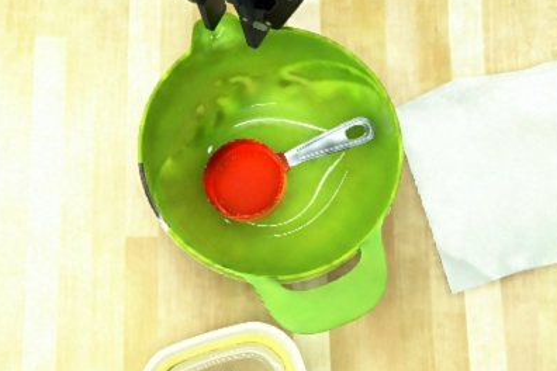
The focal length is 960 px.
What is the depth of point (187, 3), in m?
0.802
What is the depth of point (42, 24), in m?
0.806
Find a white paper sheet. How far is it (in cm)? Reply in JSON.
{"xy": [483, 201], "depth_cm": 74.7}
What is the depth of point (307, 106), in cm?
75.7
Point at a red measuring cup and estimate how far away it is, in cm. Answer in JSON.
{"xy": [260, 177], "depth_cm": 74.7}
